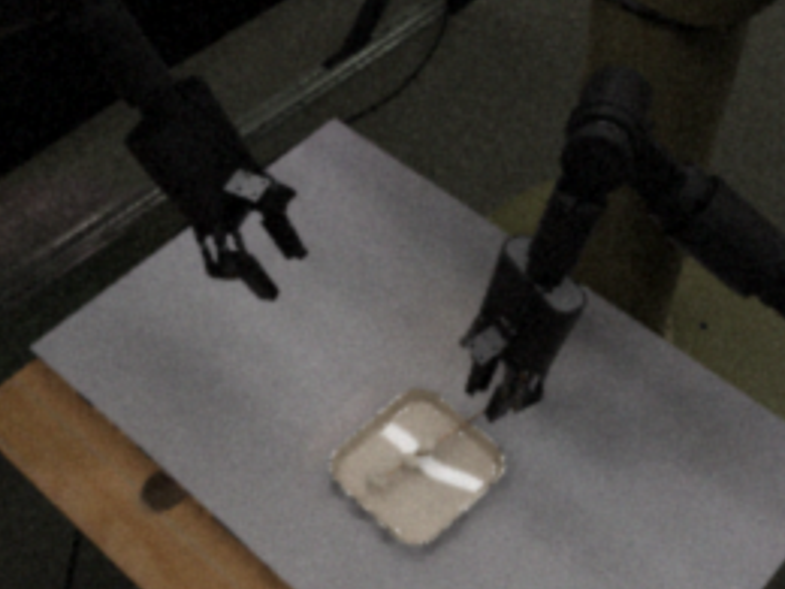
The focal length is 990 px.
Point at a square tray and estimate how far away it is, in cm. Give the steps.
Pixel: (378, 448)
Endpoints: (368, 511), (463, 417)
Apparent span = sqrt((463 - 368)^2 + (511 - 417)^2) = 134 px
Real span: about 14.8 cm
Depth = focal length * real span / apparent span = 990 * 14.8 / 134 = 109.3 cm
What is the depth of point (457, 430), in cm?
109.3
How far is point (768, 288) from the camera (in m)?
0.876
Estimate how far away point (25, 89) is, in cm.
185.7
